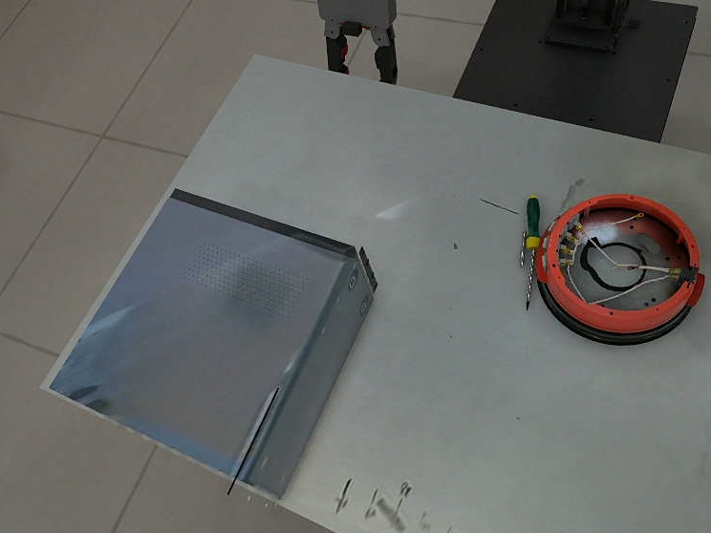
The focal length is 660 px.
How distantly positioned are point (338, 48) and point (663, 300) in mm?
961

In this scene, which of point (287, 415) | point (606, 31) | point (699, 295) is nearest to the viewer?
point (287, 415)

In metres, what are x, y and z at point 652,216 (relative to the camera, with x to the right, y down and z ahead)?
(0.473, -0.080, 1.059)

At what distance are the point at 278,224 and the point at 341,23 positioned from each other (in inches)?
27.59

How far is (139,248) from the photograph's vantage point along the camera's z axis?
3.465 ft

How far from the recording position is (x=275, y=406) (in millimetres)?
901

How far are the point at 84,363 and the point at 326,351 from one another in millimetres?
358

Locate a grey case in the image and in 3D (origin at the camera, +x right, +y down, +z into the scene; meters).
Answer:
(273, 332), at (-0.117, 0.095, 0.951)

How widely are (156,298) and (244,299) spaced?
0.141 meters

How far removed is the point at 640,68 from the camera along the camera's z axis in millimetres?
1654

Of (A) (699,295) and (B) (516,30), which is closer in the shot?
(A) (699,295)

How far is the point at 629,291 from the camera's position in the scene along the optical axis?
0.999m

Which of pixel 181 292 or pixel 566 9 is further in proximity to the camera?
pixel 566 9

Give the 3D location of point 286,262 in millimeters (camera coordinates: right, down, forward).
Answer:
(-105, -6, 1000)

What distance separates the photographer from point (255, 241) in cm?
102.6

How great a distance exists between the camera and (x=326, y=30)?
155.9cm

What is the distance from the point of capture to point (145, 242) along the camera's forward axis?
1060 mm

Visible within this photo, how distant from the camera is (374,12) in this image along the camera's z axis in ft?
4.819
